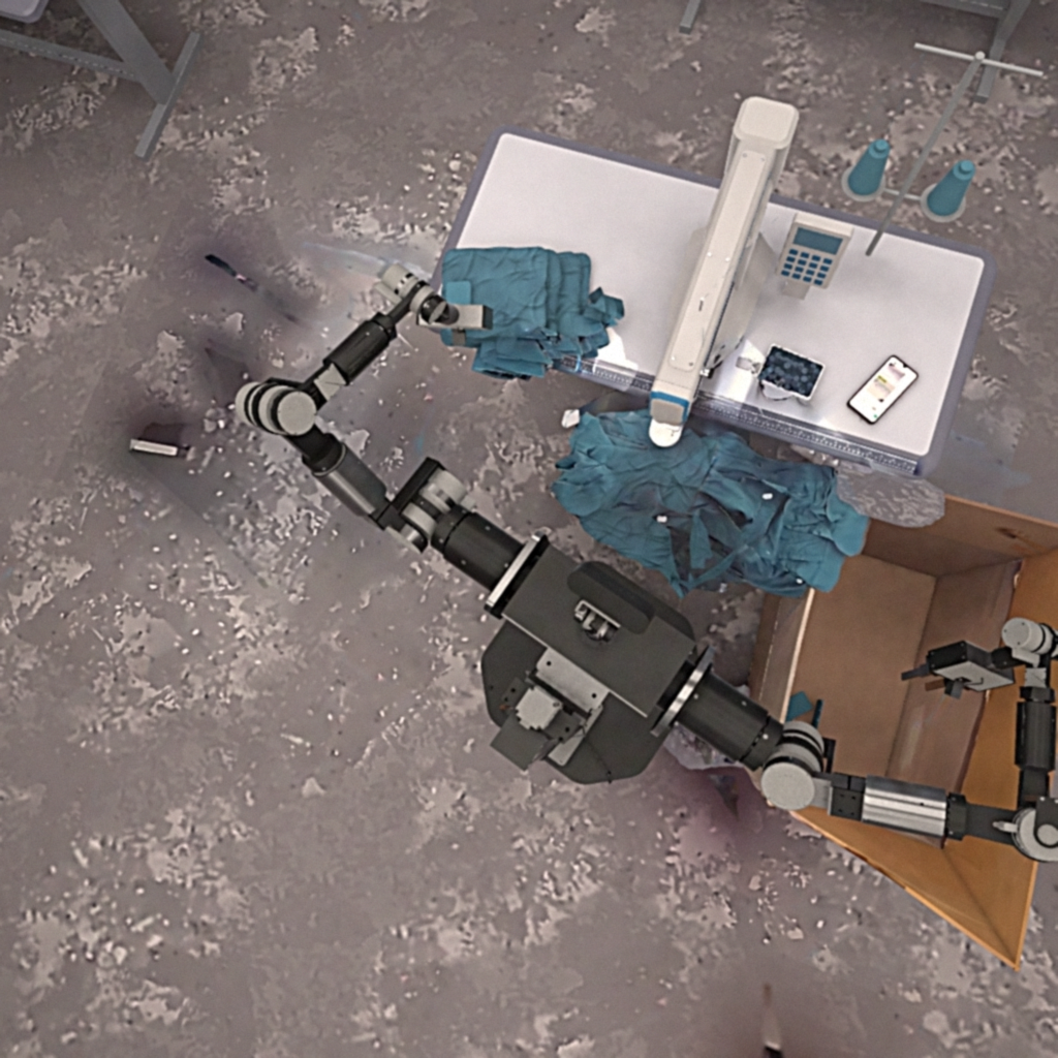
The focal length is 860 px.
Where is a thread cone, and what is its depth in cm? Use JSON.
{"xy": [871, 176], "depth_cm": 169.1}
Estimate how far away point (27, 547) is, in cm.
287.1
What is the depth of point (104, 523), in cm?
285.8
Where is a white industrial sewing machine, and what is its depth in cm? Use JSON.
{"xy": [742, 198], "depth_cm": 162.3}
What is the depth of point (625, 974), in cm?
243.6
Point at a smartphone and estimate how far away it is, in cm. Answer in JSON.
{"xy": [880, 394], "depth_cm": 190.9}
